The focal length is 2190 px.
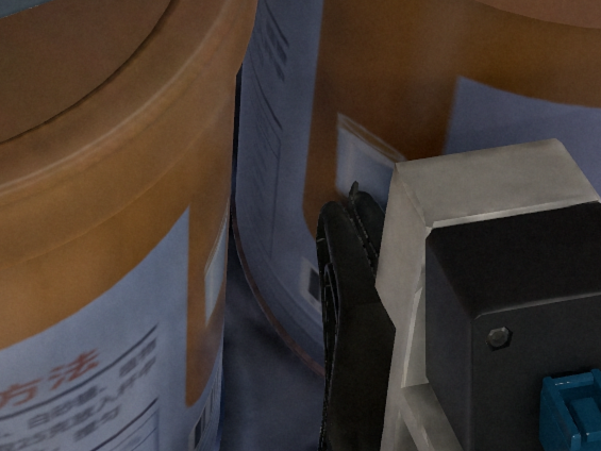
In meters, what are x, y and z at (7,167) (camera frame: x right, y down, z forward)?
(-0.045, -0.009, 0.335)

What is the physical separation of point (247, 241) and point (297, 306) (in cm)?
2.7

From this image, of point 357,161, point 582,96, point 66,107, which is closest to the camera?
point 66,107

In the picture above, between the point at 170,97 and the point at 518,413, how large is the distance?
0.074 meters

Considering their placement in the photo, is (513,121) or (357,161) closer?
(513,121)

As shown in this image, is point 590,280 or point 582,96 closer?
point 590,280

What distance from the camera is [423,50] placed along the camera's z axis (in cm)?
40.6

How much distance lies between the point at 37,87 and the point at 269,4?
112 millimetres

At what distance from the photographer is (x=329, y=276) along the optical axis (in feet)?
1.468

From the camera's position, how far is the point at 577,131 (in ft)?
1.358

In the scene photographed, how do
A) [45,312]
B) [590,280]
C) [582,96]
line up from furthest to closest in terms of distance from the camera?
[582,96], [45,312], [590,280]

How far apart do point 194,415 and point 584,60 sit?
0.129 m

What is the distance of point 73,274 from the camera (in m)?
0.370

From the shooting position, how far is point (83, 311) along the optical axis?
1.255 ft

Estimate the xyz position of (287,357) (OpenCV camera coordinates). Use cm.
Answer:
(-0.3, 3.3, 53.9)

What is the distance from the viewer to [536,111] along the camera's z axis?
1.344 feet

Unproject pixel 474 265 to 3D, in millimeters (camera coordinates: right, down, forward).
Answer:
(26, 6, 325)

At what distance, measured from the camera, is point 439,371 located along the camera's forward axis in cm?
33.9

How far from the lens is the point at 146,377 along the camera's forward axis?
0.425 meters

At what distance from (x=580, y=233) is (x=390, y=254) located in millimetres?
35

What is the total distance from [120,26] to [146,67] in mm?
11

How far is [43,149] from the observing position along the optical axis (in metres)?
0.337

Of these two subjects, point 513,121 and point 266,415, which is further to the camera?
point 266,415
